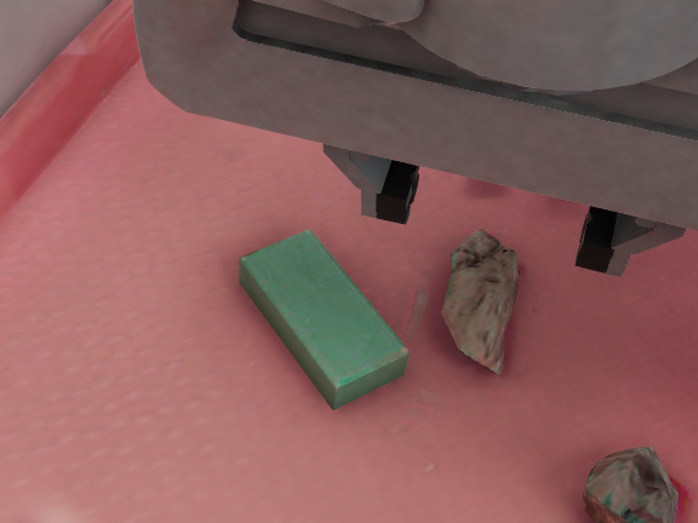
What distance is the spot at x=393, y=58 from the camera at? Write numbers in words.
twenty-seven centimetres
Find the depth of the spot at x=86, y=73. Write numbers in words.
forty-four centimetres
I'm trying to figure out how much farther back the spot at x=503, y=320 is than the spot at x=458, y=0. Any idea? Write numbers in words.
seventeen centimetres
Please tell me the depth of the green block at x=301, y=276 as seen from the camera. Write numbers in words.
thirty-seven centimetres
